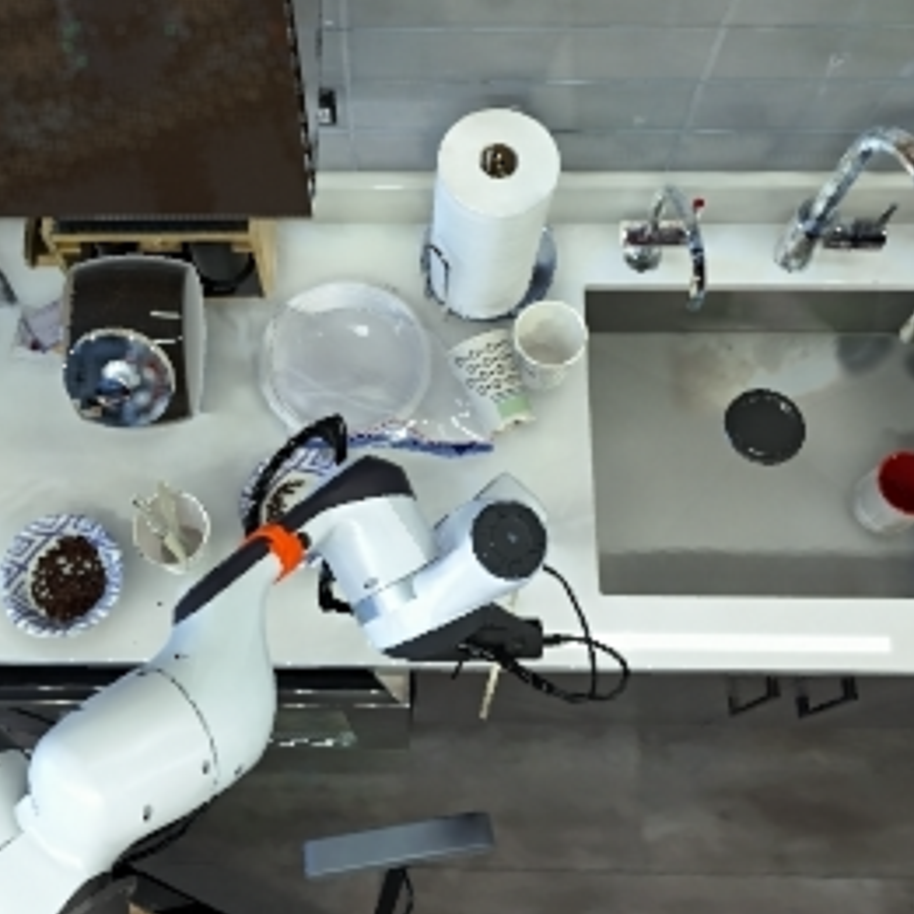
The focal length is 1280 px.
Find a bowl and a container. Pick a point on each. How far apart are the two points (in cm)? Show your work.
Bowl: pixel (50, 527), depth ~ 157.6 cm
Container: pixel (138, 292), depth ~ 151.1 cm
Gap across the image ~ 31.1 cm
Depth gap = 157.6 - 151.1 = 6.5 cm
Straight-line distance = sqrt(gap across the image**2 + depth gap**2) = sqrt(31.1**2 + 6.5**2) = 31.8 cm
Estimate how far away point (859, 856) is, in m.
2.221
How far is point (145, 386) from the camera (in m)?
1.507
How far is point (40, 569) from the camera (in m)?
1.582
